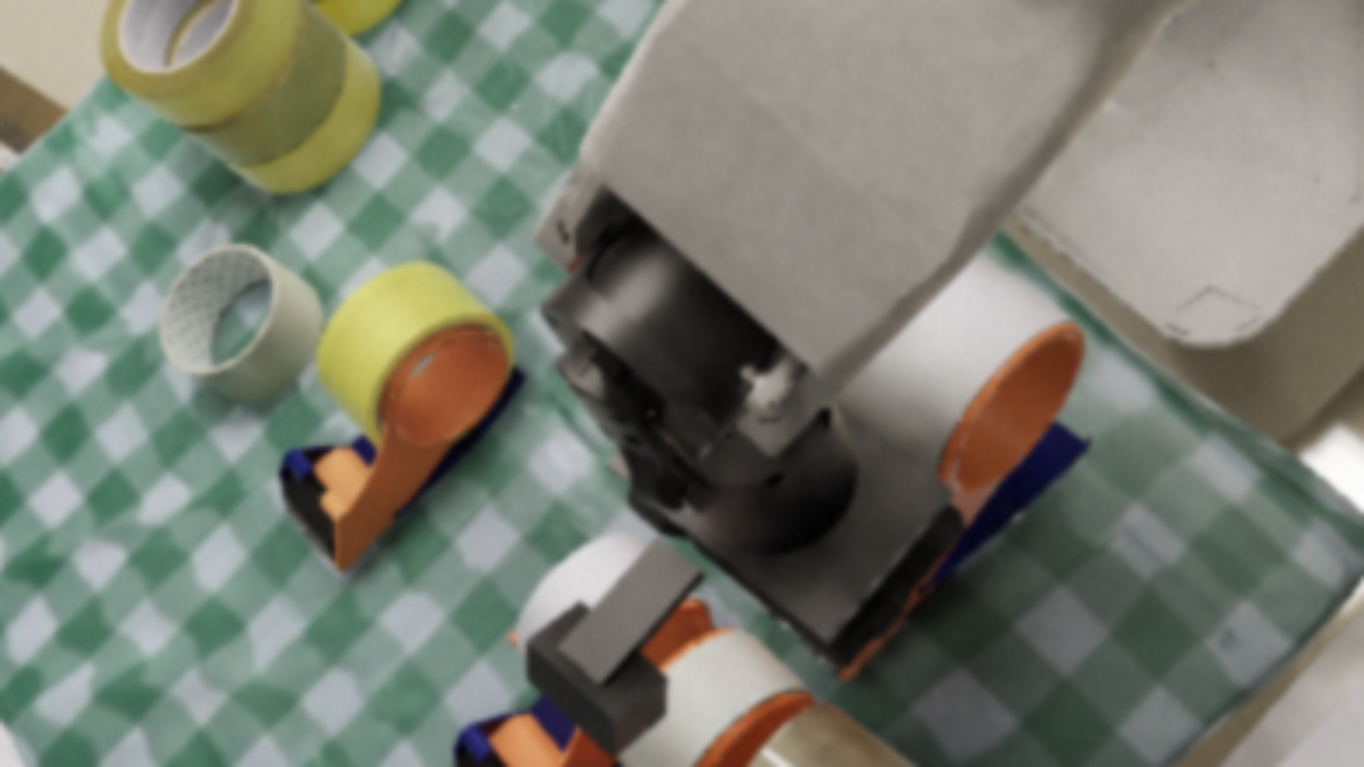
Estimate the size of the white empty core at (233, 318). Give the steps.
Physical span ~ 9.6 cm
Endpoints: (174, 279), (306, 367)
Apparent span = sqrt((306 - 174)**2 + (367 - 279)**2) = 159 px
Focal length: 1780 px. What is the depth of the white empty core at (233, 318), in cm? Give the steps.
Distance = focal length * physical span / apparent span = 1780 * 9.6 / 159 = 107.5 cm
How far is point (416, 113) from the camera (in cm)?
110.1
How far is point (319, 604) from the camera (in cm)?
98.7
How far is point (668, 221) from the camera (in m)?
0.441
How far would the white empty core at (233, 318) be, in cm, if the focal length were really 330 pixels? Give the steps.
Distance = focal length * physical span / apparent span = 330 * 9.6 / 159 = 19.9 cm
